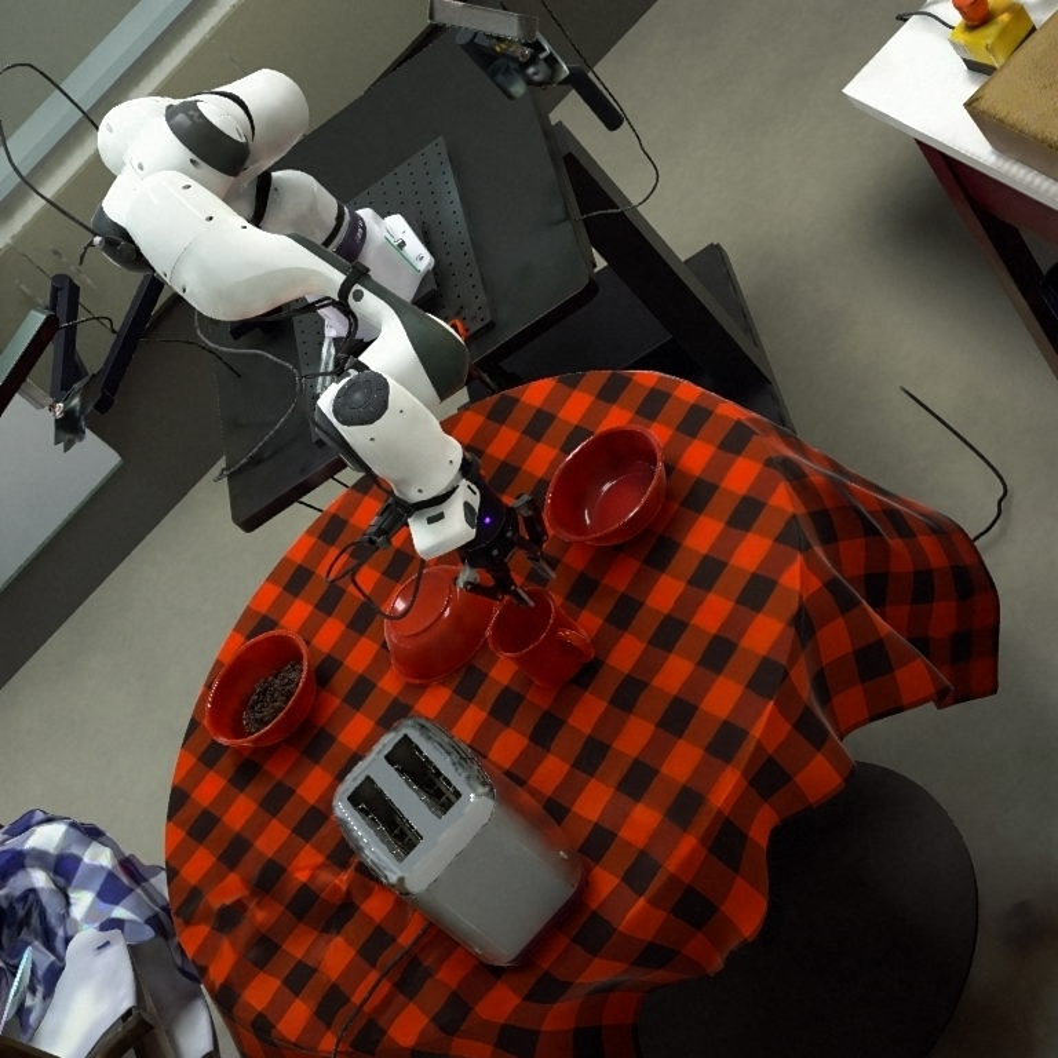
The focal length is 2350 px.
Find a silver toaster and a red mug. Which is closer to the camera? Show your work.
Silver toaster: pixel (478, 828), depth ≈ 236.1 cm
Red mug: pixel (536, 646), depth ≈ 261.1 cm
Compare the depths: 236.1 < 261.1
Closer to the camera: silver toaster
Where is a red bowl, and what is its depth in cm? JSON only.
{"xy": [616, 496], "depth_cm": 277.8}
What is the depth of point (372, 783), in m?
2.491
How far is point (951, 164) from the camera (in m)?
2.901
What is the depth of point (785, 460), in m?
2.675
